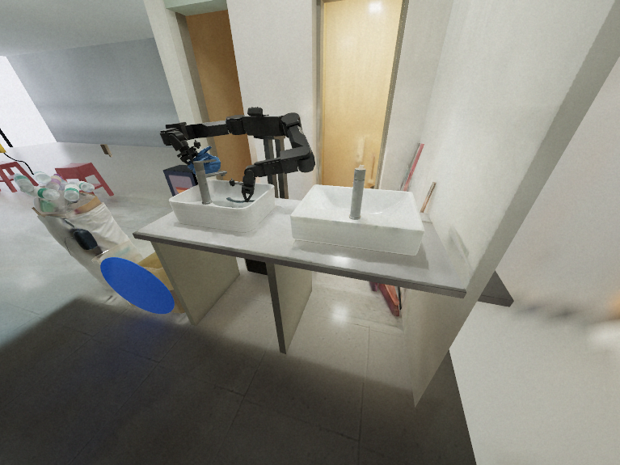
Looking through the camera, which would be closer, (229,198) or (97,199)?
(229,198)

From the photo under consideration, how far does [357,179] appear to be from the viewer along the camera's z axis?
2.577ft

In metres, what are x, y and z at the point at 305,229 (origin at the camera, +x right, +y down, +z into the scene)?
(-0.019, -0.014, 0.930)

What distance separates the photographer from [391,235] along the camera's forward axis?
2.742 feet

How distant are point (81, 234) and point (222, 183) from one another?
0.90 m

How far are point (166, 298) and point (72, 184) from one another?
0.95 meters

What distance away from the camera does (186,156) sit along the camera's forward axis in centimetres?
119.3

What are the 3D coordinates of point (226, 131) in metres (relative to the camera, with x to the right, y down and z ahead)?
(-0.560, -0.683, 1.441)

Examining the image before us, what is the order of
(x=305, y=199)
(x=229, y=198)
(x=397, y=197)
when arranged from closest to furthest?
(x=305, y=199) < (x=397, y=197) < (x=229, y=198)

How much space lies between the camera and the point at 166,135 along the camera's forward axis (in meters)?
1.16

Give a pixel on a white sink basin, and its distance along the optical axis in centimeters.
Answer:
(320, 214), 91.6 centimeters

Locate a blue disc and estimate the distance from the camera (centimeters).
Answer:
[134, 278], 140.8 centimeters

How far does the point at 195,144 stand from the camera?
1.18 meters

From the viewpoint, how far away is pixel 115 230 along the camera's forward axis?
165.1cm

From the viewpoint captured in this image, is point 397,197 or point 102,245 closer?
point 397,197

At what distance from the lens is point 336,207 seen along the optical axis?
1.21 meters

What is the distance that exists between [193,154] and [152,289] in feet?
3.09

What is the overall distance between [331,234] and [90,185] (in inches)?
66.30

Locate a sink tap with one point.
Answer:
(357, 205)

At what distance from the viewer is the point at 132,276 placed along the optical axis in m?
1.40
